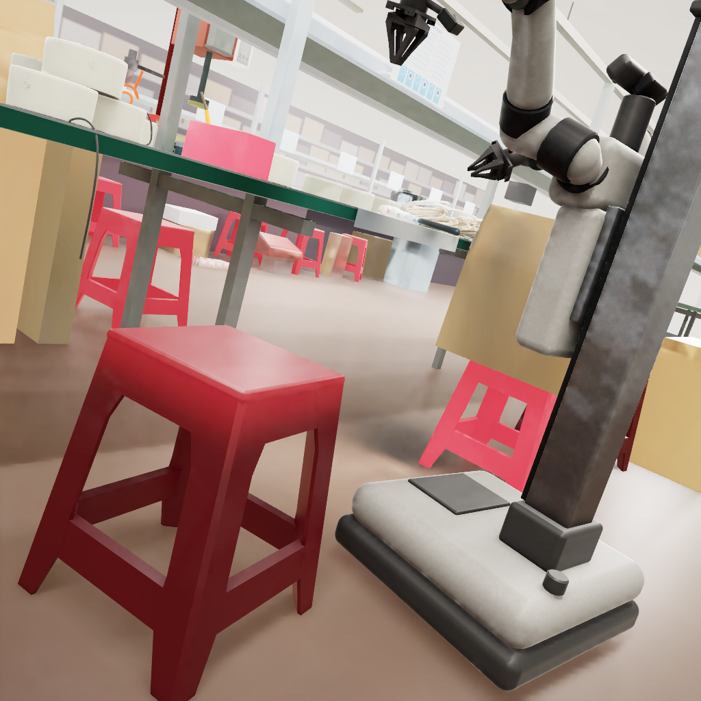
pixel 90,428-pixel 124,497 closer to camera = pixel 90,428
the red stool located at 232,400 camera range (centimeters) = 86
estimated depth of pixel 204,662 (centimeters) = 93
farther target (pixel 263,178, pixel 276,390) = pixel 263,178
